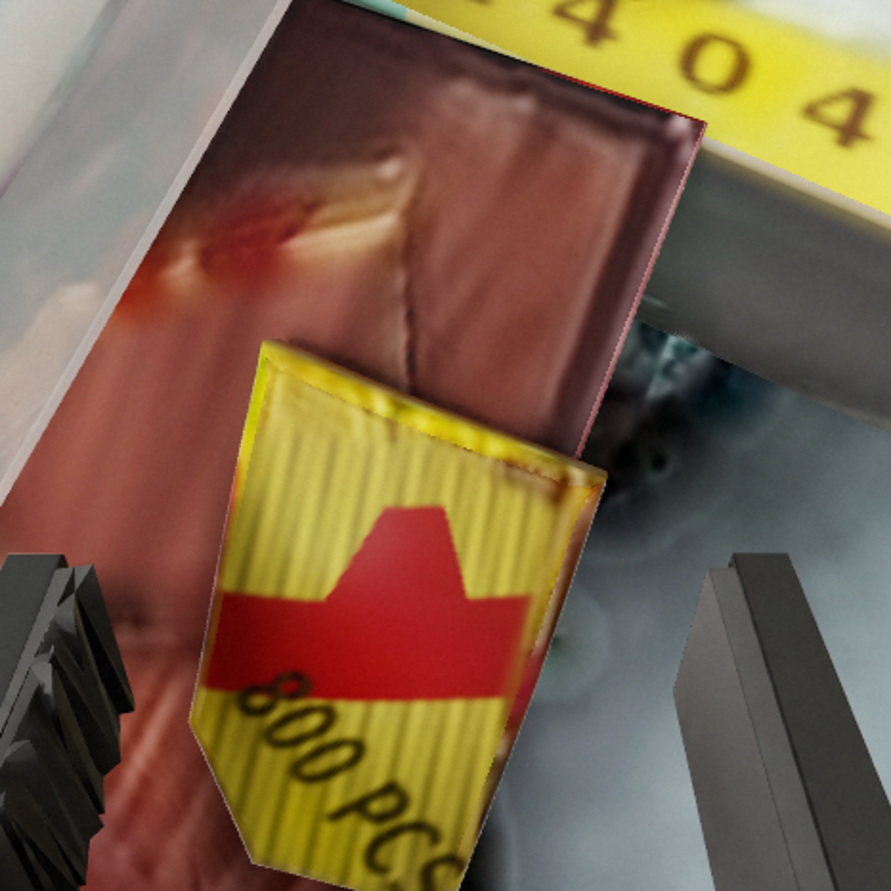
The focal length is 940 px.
Along the tool axis, the spot at pixel column 433, row 199 sits beyond the tool tip by 73 millimeters.
Straight-line range from the fingertips to the spot at pixel column 385, row 446: 37 millimeters.
